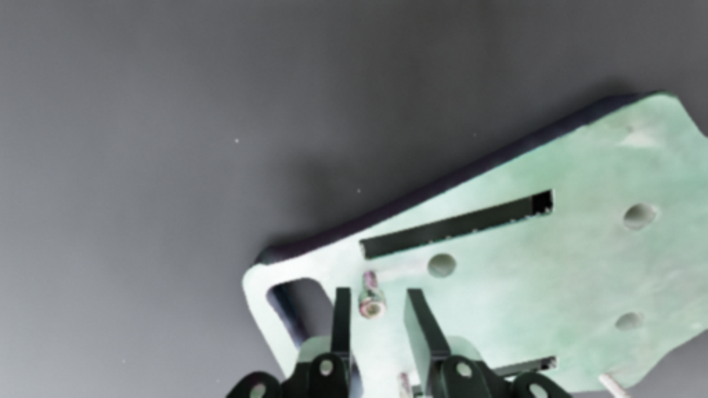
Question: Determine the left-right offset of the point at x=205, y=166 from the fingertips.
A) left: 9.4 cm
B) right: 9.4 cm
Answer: A)

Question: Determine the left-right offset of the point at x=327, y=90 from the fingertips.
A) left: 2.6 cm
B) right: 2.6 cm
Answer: A)

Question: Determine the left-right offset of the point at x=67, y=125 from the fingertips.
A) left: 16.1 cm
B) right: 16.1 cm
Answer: A)

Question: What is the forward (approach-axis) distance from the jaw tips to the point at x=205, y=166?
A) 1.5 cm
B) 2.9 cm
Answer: B)

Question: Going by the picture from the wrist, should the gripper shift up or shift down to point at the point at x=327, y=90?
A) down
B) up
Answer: B)

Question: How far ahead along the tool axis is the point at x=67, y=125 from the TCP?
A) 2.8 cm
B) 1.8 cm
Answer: A)

